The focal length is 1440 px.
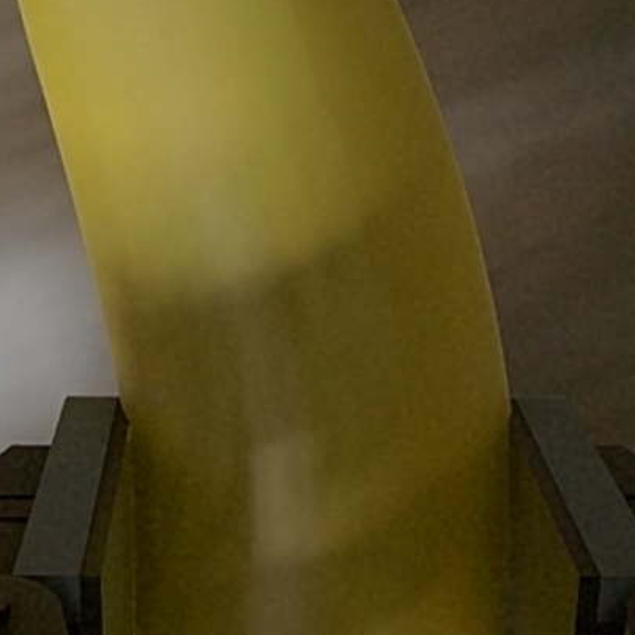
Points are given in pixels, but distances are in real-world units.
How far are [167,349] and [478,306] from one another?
2.9 cm

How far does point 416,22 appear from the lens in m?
0.22

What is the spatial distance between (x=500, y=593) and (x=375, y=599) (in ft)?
0.05

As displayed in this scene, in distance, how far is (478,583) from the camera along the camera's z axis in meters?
0.13

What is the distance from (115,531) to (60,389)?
110 mm

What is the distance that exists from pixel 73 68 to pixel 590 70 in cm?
11.7

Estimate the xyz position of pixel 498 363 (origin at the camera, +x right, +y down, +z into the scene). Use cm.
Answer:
(1.7, 0.4, 13.3)

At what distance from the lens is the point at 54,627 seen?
0.321 ft

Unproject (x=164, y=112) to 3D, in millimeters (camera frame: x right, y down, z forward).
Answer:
(-12, -16, 116)

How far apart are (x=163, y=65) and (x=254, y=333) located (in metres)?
0.02

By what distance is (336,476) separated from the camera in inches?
4.74

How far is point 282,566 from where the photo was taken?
122 millimetres

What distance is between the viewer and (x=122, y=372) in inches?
5.16

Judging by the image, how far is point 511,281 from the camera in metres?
0.23

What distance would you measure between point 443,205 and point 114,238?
0.03 metres

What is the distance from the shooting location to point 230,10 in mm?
114

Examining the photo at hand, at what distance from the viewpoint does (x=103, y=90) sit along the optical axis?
0.12 metres

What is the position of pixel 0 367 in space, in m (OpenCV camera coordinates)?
(-0.050, 0.008, 0.224)
